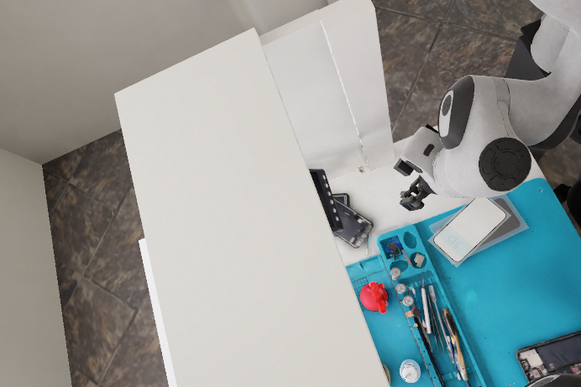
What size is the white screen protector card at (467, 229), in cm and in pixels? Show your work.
Actual size: about 15.5 cm
Endpoints: (442, 254), (496, 202)
Size in the image = sqrt((496 - 442)^2 + (254 - 202)^2) = 75 px
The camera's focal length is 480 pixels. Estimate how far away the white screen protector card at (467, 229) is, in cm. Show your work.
Depth = focal length * actual size / size in the image = 480 * 15.5 / 75 = 99.2 cm
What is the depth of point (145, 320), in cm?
201.8
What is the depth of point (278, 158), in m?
0.51
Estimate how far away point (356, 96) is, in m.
0.73
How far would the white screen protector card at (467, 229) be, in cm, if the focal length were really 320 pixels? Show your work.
Depth = focal length * actual size / size in the image = 320 * 15.5 / 75 = 66.1 cm
